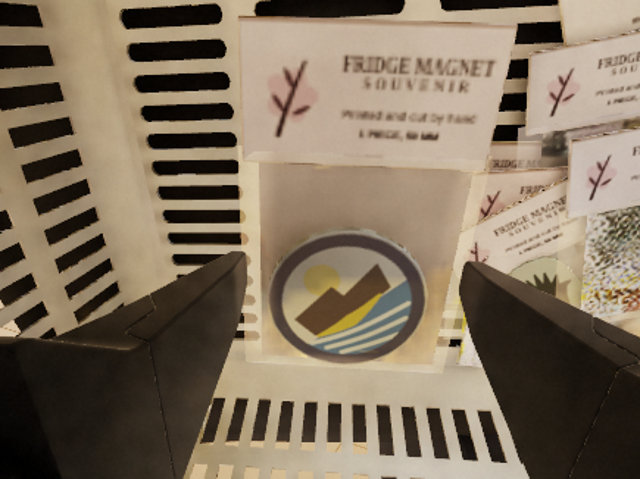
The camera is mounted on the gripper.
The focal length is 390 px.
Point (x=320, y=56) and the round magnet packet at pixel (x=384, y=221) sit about 42 millimetres from each other.
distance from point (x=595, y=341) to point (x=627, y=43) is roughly 137 millimetres
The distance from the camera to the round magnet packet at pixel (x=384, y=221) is 100 millimetres.
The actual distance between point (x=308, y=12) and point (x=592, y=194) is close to 144 millimetres.
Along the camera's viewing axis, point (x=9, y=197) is 132 millimetres out.
